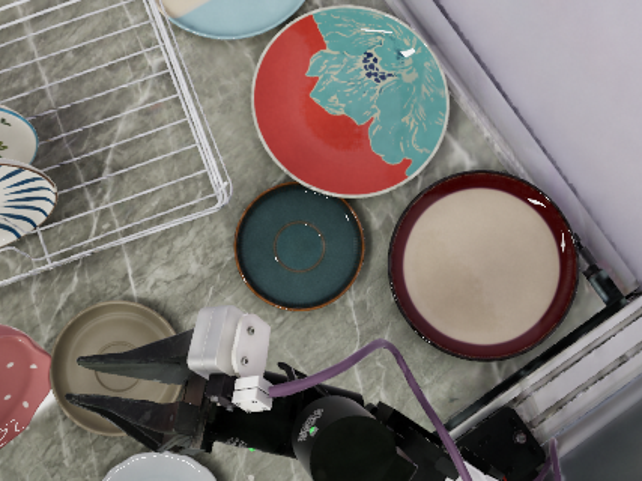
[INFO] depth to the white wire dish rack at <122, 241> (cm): 89.7
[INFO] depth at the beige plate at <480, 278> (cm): 100.1
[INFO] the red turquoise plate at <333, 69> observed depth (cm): 102.0
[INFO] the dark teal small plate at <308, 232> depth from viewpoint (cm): 100.5
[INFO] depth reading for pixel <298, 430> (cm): 61.7
